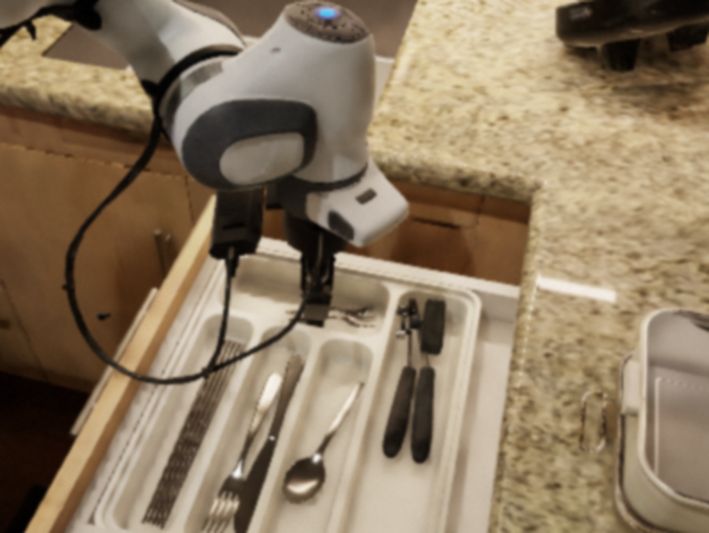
Prompt: With the white cutlery tray @ 399,530 as zero, what's the depth of point 93,228?
Response: 18.7 inches.

Prompt: Which would the camera see as farther away: point 170,233 or the spoon @ 308,480?
Response: Point 170,233.

Prompt: Find the distance between point 650,135 and the camera.
Response: 37.4 inches.

Prompt: Which one's further back, the black utensil @ 402,397 or point 668,120?
Response: Point 668,120.

Prompt: Please compute the straight-line distance between the white cutlery tray @ 399,530 and the spoon @ 308,480.
Response: 3.9 inches.

Prompt: how far away is point 688,185 from the camera in this shot
Response: 34.8 inches.

